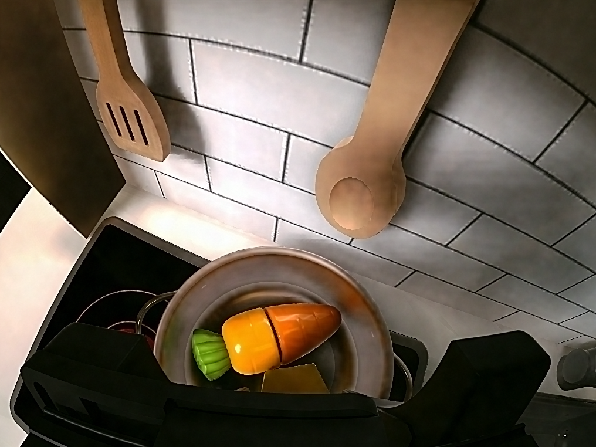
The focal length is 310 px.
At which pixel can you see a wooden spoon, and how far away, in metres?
(413, 57), 0.064 metres

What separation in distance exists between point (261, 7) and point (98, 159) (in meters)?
0.18

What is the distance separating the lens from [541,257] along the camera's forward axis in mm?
133

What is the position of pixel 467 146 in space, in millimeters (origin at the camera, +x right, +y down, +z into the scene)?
(66, -30, 104)

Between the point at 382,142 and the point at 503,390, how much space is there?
0.07 meters

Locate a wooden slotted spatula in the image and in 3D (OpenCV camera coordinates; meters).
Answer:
(132, 104), at (-0.074, -0.053, 0.116)

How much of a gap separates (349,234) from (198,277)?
0.08m

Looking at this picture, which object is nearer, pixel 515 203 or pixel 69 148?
pixel 515 203

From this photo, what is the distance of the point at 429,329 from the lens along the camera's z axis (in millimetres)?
209

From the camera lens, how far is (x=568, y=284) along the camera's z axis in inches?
5.48

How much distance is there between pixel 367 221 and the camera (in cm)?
12.4

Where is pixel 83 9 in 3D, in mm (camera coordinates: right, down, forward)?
(-82, -82, 76)

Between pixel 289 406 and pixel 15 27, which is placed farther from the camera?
pixel 15 27

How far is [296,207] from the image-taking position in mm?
181

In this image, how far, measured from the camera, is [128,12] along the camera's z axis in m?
0.10

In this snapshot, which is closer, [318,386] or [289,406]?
[289,406]

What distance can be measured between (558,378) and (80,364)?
0.34m

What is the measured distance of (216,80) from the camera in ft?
0.40

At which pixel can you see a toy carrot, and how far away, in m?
[299, 338], 0.159 m

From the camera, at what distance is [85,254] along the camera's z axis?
20.0cm
